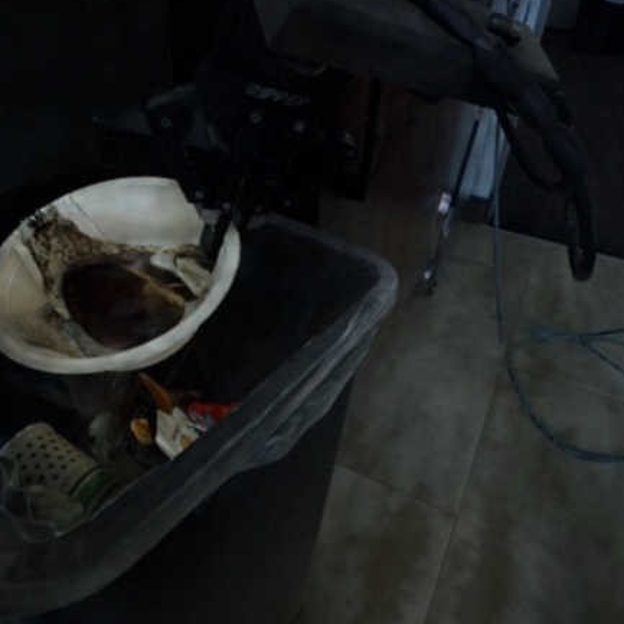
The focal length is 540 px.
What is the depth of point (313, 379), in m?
0.376
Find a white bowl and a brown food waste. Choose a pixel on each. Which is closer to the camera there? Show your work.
White bowl: at (30, 323), depth: about 33.0 cm
Brown food waste: at (82, 255), depth: about 37.5 cm
Compare the depths: 33.0 < 37.5
Answer: white bowl
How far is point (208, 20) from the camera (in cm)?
109.8
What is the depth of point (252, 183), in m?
0.320
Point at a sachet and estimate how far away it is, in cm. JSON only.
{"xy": [166, 441], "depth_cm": 46.9}
